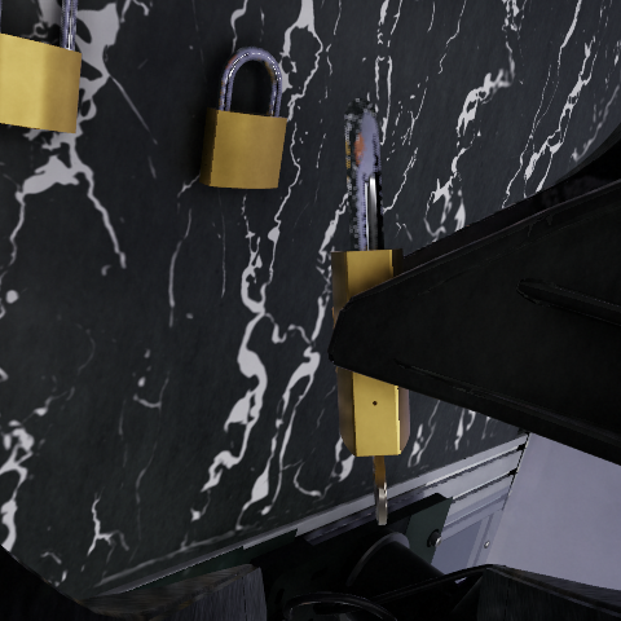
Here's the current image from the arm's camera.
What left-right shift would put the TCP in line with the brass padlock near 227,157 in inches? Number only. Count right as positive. -2.1
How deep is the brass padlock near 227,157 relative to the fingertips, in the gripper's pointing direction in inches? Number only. 7.6
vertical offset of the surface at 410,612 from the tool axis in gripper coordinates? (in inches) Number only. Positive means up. -10.7
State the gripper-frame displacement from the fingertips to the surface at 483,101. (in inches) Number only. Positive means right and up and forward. [3.0, 0.7, 14.0]
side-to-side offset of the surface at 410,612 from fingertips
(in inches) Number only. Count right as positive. 1.3
